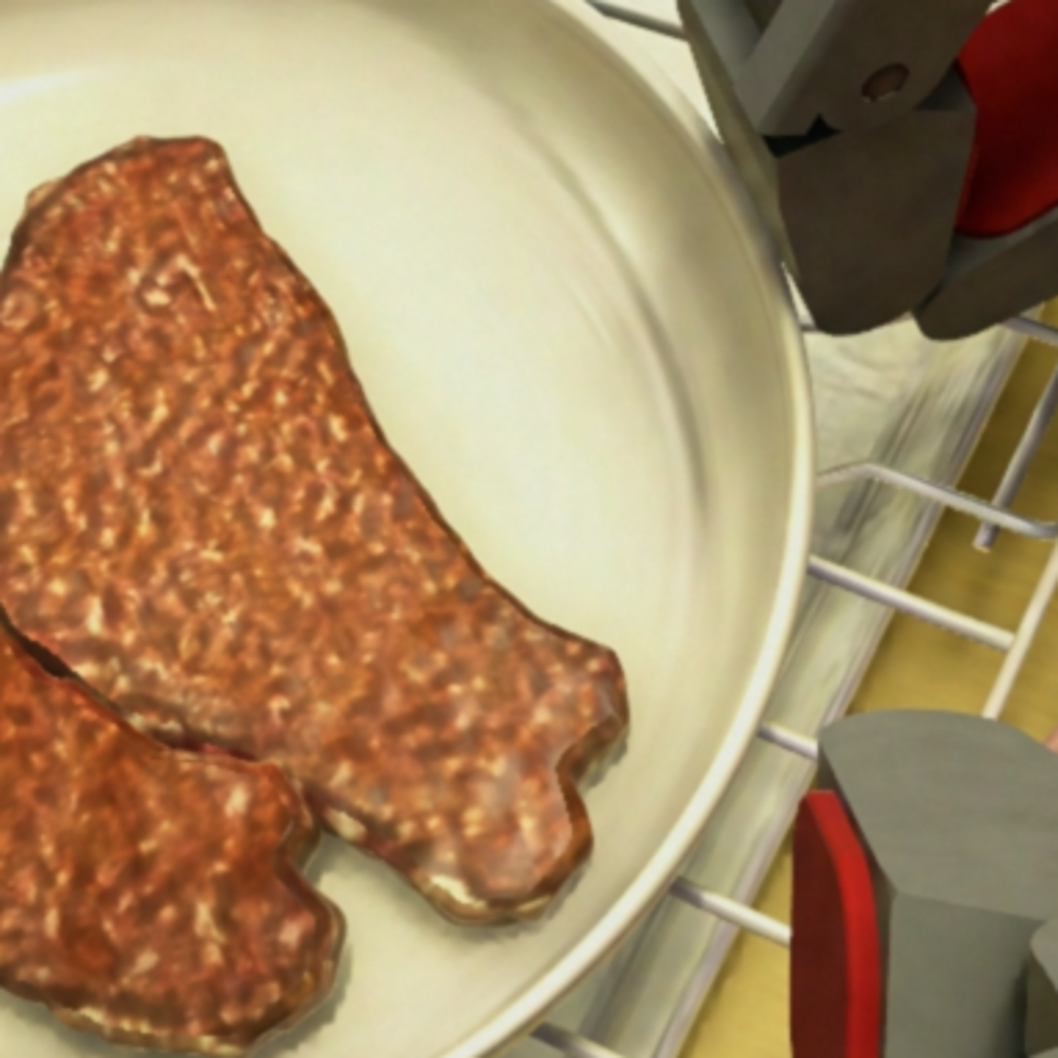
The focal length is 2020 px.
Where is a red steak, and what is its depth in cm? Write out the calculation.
Location: (131, 388)
Opposite edges: (96, 700), (405, 461)
Span in pixels = √((405 - 96)² + (700 - 461)²) = 391 px
Actual span ≈ 5.7 cm
Depth = focal length · actual span / span in pixels = 2020 · 5.7 / 391 = 29.4 cm
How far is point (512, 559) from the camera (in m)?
0.30
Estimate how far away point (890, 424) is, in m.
0.39
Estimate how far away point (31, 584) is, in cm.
29.8
